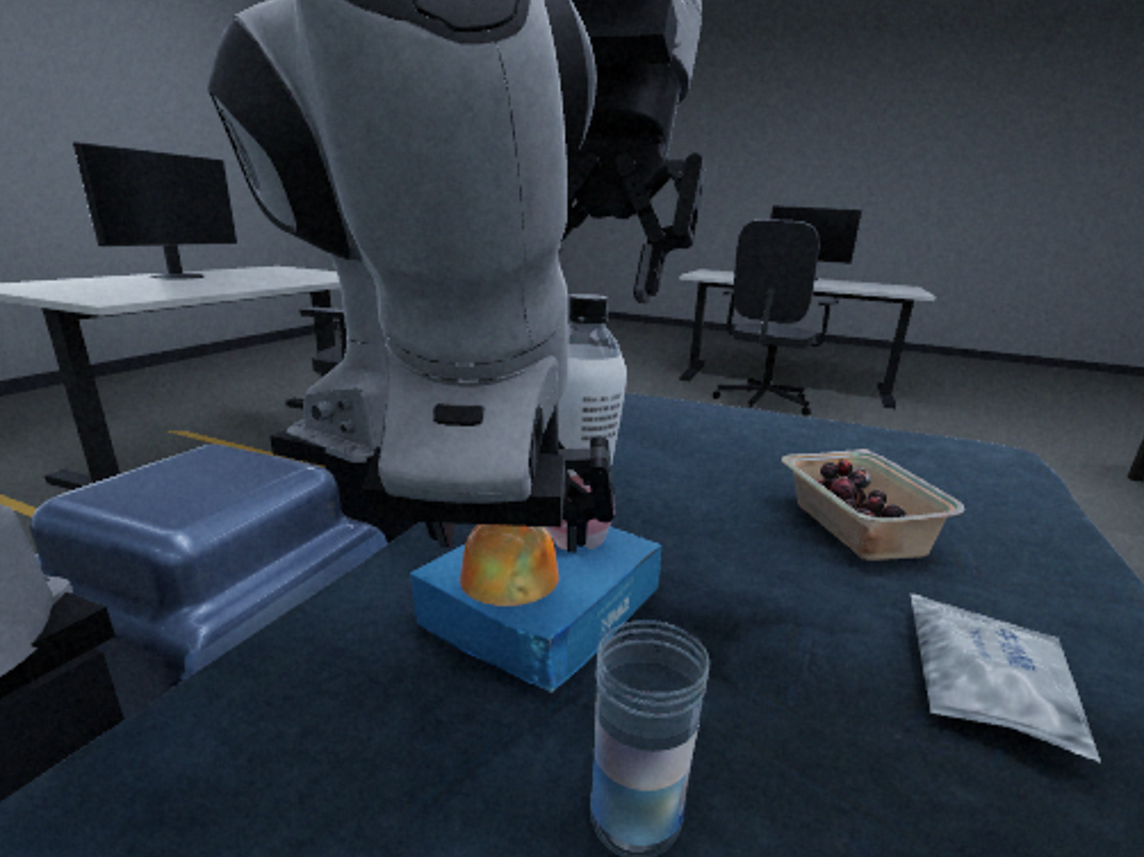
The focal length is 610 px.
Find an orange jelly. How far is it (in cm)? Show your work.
Position in the image: (495, 568)
Opposite edges: (460, 565), (555, 565)
Apparent span = 555 - 460 = 95 px
Physical span ≈ 7.0 cm
Distance from the camera = focal length * physical span / apparent span = 610 * 7.0 / 95 = 44.9 cm
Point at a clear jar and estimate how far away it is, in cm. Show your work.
Position in the image: (673, 662)
Opposite edges: (595, 737), (694, 741)
Apparent span = sqrt((694 - 595)^2 + (741 - 737)^2) = 99 px
Physical span ≈ 4.9 cm
Distance from the camera = focal length * physical span / apparent span = 610 * 4.9 / 99 = 30.2 cm
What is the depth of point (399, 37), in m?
0.176
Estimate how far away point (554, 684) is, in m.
0.437
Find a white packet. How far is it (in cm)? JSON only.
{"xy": [955, 662], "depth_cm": 45.1}
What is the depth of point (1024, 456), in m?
0.974
